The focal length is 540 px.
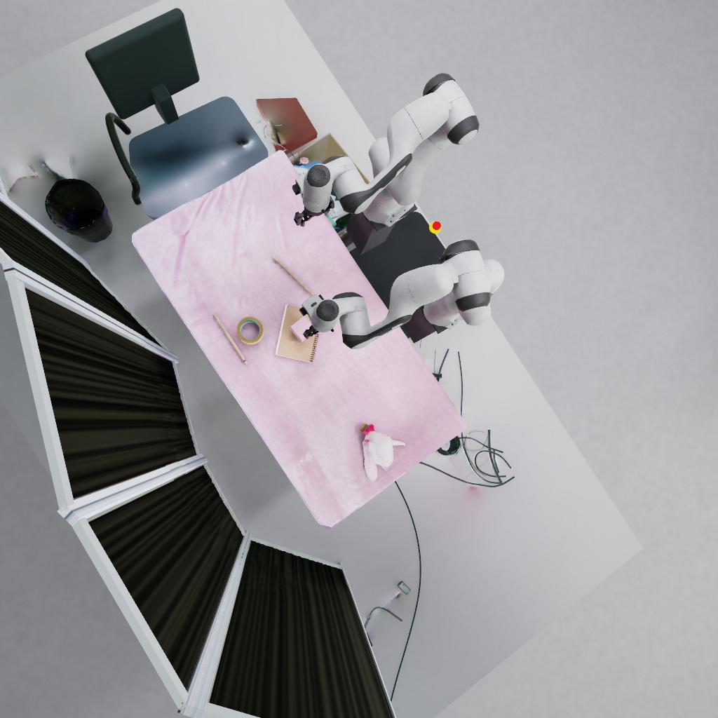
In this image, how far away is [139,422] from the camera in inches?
70.65

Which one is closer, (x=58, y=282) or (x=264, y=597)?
(x=58, y=282)

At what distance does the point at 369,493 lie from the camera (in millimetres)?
2149

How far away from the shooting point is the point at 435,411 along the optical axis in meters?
2.22

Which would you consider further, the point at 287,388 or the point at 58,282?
the point at 287,388

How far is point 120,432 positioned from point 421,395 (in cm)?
115.4

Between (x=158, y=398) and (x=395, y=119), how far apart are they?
1.39m

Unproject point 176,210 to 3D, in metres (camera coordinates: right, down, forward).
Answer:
(-0.729, -0.595, 2.161)

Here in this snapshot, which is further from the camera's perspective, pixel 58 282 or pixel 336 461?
pixel 336 461

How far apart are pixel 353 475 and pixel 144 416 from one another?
814 millimetres

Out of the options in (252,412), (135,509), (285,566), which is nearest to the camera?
(135,509)

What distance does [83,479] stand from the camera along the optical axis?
3.939ft

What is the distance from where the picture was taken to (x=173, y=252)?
6.993ft

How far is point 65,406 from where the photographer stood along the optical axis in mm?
1217

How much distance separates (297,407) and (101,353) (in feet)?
2.59

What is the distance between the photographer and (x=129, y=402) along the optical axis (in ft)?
5.71

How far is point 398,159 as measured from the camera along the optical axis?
63.44 inches

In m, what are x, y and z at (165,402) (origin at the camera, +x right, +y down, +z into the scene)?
(-0.821, 0.183, 2.300)

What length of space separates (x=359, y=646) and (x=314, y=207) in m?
1.41

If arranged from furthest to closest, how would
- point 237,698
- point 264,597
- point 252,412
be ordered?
1. point 252,412
2. point 264,597
3. point 237,698

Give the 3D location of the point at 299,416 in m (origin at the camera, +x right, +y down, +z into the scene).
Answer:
(-0.237, 0.229, 2.142)

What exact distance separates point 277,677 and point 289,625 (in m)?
0.38

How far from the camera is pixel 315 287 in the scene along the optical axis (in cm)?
220.6
